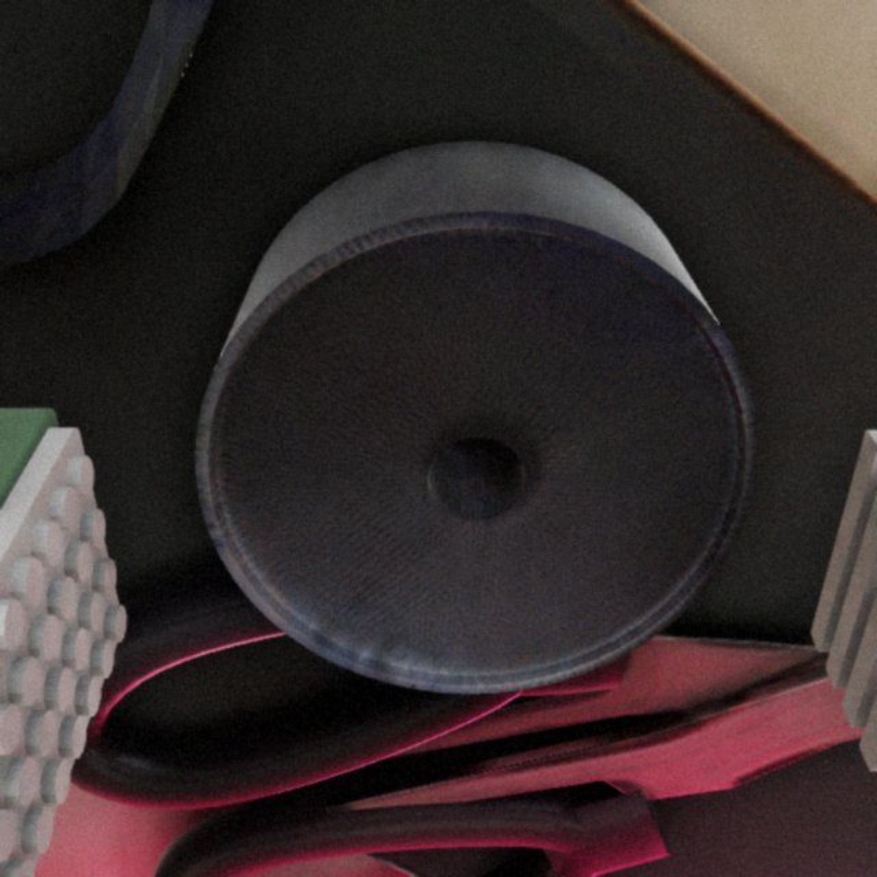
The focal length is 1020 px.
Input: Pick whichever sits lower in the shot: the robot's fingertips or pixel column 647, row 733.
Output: Pixel column 647, row 733
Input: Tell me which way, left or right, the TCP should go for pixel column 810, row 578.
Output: Right
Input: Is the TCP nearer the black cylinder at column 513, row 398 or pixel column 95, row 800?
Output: The black cylinder at column 513, row 398
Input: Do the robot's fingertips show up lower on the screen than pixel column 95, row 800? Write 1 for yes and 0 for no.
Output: 0
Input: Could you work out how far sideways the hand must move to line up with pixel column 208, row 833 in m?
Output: Left: 0.03 metres
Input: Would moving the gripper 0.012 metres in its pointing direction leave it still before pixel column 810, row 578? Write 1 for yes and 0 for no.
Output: 1
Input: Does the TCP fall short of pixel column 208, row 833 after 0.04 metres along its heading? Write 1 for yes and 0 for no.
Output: 0
